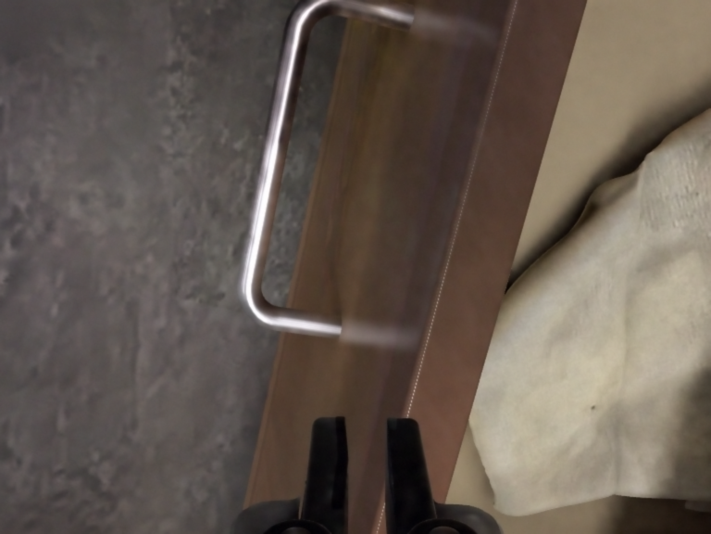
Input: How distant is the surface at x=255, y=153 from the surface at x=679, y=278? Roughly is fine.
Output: 74 cm.
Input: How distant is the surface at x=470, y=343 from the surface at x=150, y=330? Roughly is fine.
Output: 90 cm.
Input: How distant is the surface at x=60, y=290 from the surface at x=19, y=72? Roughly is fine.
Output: 26 cm.
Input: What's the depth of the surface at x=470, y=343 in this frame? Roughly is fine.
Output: 20 cm.
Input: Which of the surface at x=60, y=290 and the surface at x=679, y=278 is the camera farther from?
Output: The surface at x=60, y=290.
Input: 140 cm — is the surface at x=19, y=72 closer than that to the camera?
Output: Yes.
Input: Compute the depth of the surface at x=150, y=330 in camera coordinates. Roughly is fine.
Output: 105 cm.
